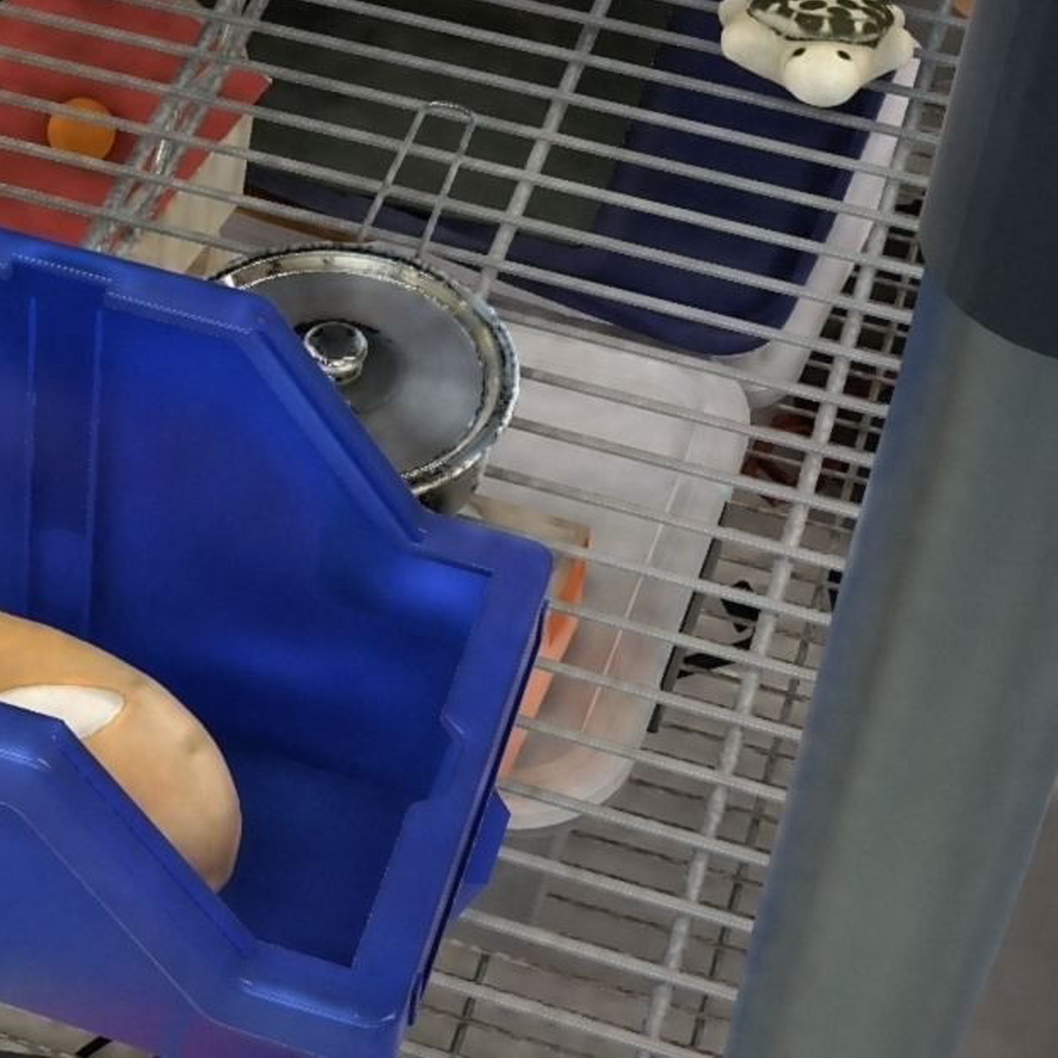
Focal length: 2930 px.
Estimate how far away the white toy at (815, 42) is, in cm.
88.5
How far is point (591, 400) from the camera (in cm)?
139.6
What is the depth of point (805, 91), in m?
0.881
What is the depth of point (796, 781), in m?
0.300
